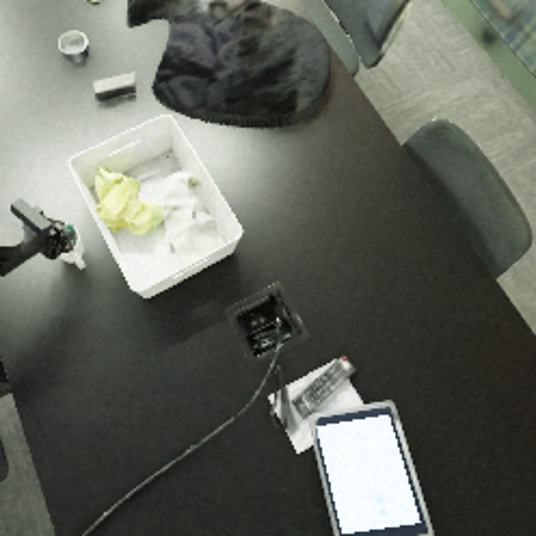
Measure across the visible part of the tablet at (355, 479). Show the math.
Real size ≈ 19.3 cm
Edge pixels: (324, 487), (413, 466)
Apparent size = √((413 - 324)² + (487 - 466)²) = 91 px
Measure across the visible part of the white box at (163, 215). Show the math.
Real size ≈ 40.0 cm
Edge pixels: (121, 134), (194, 274)
Apparent size = √((194 - 121)² + (274 - 134)²) = 158 px
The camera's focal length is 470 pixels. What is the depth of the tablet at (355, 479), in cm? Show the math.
Depth = focal length × real size / apparent size = 470 × 19.3 / 91 = 99.7 cm
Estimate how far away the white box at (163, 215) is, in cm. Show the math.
Depth = focal length × real size / apparent size = 470 × 40.0 / 158 = 119.0 cm
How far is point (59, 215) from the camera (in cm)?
126.6
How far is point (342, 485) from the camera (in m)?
1.011
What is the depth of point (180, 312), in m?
1.182
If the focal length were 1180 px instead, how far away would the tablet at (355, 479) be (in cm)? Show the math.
Depth = focal length × real size / apparent size = 1180 × 19.3 / 91 = 250.3 cm
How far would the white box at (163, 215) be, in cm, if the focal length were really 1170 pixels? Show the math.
Depth = focal length × real size / apparent size = 1170 × 40.0 / 158 = 296.2 cm
